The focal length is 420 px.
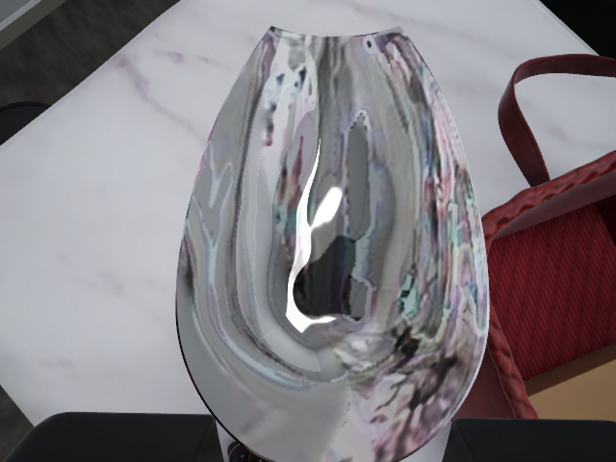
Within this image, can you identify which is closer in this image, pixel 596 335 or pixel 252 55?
pixel 252 55

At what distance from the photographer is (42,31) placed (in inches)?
45.79

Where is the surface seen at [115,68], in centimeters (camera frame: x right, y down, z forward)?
(-18.8, -15.9, 40.8)

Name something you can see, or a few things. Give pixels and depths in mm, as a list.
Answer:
- silver metal scoop (324, 209): 190 mm

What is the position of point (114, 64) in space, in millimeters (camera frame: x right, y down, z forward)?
(-190, -163, 408)

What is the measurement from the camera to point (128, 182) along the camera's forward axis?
39.3 cm

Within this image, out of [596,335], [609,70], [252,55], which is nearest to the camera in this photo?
[252,55]

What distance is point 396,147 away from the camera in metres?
0.183

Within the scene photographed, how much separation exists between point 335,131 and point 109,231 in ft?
0.916

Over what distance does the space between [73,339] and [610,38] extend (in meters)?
0.977

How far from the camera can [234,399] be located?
140mm

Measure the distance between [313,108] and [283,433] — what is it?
13.7cm

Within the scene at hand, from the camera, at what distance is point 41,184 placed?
15.29 inches

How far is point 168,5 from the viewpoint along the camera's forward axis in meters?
1.193

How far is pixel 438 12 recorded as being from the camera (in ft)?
1.425

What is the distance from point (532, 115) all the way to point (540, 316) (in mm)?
200

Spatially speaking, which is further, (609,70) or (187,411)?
(187,411)

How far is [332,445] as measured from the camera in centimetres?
13.3
